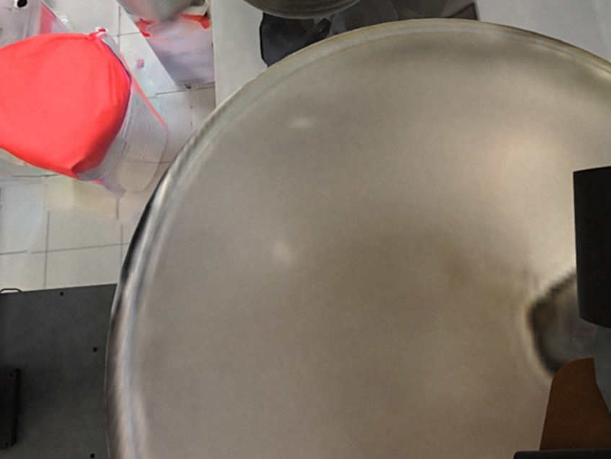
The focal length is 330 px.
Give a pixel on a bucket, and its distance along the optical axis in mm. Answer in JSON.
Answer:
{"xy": [44, 113], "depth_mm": 850}

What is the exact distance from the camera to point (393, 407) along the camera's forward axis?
3.62 inches

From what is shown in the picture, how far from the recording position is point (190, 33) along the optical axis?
1.089m

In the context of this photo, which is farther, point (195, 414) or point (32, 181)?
point (32, 181)

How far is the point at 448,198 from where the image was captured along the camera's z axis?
110mm

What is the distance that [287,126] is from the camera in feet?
0.409

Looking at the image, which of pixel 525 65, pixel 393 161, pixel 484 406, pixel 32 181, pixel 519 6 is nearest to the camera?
pixel 484 406

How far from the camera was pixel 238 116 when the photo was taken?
13.1 cm

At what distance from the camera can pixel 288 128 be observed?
124mm

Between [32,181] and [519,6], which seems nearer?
[519,6]

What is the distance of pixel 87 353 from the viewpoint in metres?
0.761

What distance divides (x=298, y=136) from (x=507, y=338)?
0.303ft

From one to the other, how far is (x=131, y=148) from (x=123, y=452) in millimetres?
1105

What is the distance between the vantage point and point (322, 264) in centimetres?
10.3

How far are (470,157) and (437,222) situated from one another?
29 mm

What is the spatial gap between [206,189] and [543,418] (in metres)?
0.122

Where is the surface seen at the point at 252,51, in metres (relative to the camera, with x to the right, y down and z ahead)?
(-0.076, -0.251, 0.463)

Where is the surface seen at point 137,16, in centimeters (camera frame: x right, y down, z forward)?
(-49.3, -62.4, 94.5)
